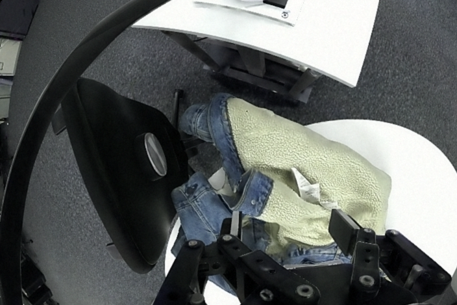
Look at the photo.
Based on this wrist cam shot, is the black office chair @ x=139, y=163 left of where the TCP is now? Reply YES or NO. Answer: YES
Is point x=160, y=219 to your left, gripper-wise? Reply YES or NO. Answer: YES
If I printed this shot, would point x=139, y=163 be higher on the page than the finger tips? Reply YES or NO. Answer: YES.
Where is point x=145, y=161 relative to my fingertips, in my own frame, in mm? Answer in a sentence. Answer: In the end effector's own frame, reaching point x=145, y=161 takes a move of 245 mm to the left, 0 mm up and 255 mm forward.
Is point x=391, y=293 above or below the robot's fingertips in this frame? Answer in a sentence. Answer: Point x=391, y=293 appears below the robot's fingertips in the frame.
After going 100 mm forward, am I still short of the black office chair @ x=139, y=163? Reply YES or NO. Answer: YES
